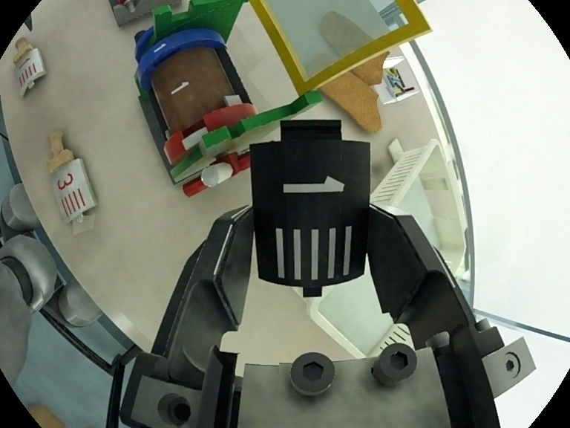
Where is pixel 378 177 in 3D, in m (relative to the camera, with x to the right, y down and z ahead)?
(0.169, -0.067, 0.378)

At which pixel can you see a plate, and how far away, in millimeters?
[318, 187], 82 millimeters

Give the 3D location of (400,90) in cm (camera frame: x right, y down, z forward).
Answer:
(25.0, -26.8, 38.8)

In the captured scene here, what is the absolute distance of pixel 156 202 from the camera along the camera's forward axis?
9.12 inches

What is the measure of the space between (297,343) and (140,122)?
398mm

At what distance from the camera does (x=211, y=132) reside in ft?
0.383

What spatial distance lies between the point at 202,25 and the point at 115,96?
157mm

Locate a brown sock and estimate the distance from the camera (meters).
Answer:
[350, 88], 0.318 meters

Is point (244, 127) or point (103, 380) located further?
point (103, 380)

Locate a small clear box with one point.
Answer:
[407,75]

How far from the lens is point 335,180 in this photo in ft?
0.268

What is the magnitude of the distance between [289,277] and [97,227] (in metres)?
0.250

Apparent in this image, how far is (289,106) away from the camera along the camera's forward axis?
136mm

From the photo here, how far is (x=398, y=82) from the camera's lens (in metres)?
0.391

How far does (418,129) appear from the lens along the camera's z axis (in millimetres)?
435

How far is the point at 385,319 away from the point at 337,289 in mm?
162

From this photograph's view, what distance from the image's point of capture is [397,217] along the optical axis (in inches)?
2.66

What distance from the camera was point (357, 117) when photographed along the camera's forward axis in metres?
0.326

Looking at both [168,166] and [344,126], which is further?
[344,126]

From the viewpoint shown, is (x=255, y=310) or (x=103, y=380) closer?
(x=255, y=310)
